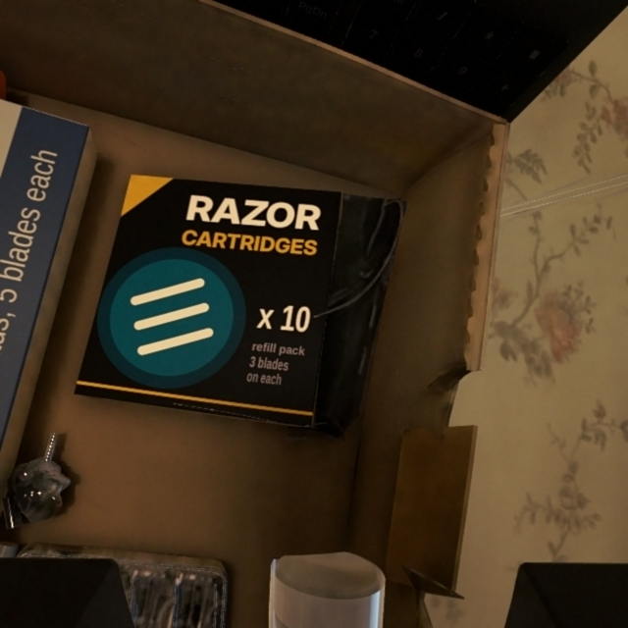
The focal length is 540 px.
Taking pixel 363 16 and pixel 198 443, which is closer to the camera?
pixel 363 16

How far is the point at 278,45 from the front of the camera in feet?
0.604

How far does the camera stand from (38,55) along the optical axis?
209 millimetres

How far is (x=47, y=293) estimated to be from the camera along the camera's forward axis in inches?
7.93

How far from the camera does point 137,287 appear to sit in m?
0.218

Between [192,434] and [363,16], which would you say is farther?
[192,434]

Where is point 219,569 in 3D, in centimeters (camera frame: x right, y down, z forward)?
(-3.7, 10.1, 21.3)

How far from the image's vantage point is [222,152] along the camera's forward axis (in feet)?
0.827

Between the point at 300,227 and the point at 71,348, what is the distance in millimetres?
107

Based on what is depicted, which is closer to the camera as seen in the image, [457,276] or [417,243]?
[457,276]

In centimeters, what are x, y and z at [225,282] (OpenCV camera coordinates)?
(-3.6, -1.3, 21.7)

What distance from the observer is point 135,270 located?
22.0cm

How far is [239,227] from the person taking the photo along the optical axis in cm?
22.2

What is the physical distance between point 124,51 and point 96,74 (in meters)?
0.021

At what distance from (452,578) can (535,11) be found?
19.2 centimetres

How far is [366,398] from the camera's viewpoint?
0.253 meters

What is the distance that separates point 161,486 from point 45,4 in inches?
7.22
